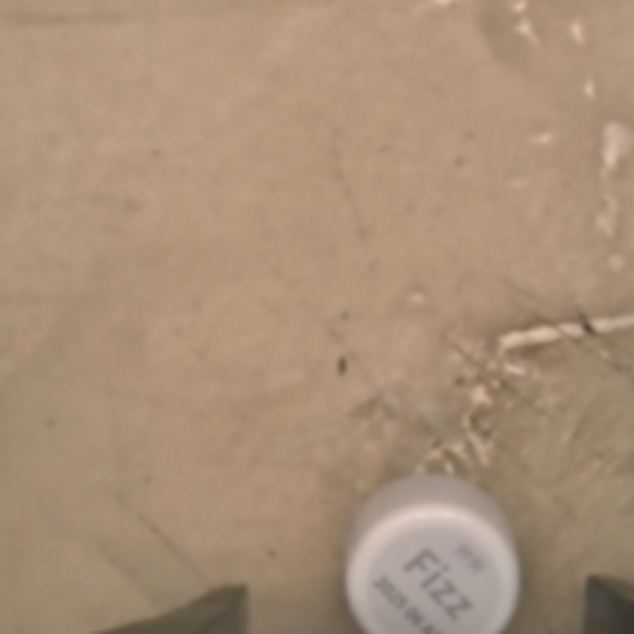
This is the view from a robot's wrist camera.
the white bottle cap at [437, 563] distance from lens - 8 in
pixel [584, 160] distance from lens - 8 in
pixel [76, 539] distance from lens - 9 in
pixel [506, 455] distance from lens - 8 in
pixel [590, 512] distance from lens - 8 in
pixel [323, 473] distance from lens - 9 in
